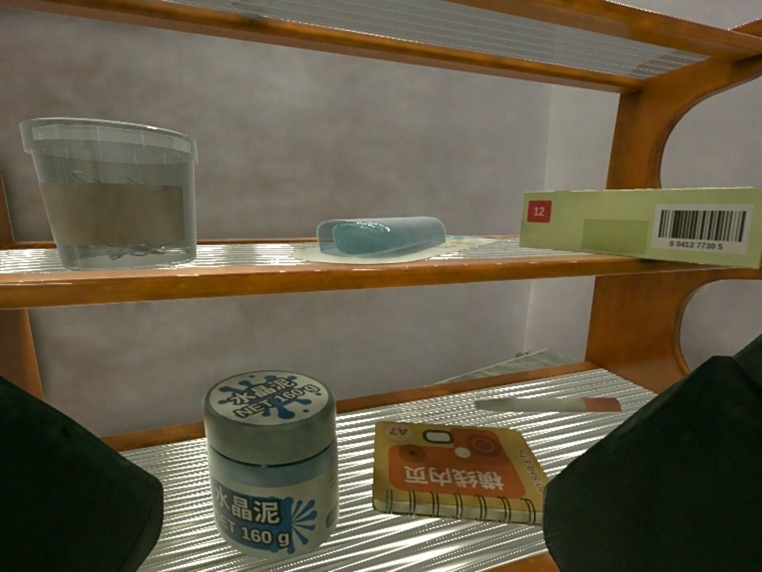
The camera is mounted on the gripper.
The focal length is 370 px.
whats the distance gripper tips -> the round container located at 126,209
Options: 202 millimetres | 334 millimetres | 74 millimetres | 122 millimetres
122 millimetres
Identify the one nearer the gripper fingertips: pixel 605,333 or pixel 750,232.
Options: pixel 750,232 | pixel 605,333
pixel 750,232
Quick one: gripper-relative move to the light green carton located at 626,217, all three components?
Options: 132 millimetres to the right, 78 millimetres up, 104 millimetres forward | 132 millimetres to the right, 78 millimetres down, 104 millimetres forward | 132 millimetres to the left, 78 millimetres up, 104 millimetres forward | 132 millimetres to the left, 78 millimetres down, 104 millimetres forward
132 millimetres to the right, 78 millimetres up, 104 millimetres forward
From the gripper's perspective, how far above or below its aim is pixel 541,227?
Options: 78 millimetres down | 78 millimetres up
78 millimetres up
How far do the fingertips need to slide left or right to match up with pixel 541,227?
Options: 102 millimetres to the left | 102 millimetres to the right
102 millimetres to the right
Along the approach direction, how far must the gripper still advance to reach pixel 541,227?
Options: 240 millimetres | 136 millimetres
136 millimetres
